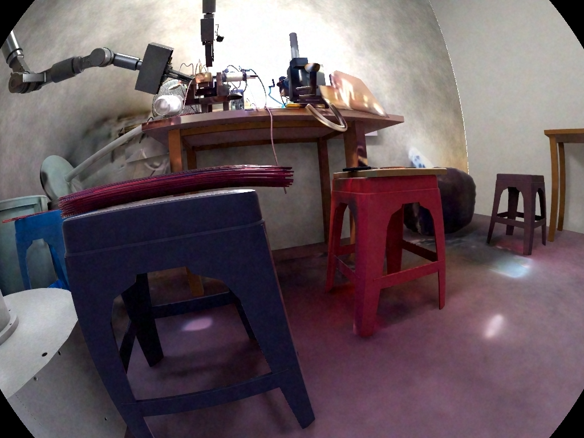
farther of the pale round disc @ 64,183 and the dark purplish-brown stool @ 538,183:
the pale round disc
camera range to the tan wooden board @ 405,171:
21 in
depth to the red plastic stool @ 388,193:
22 in
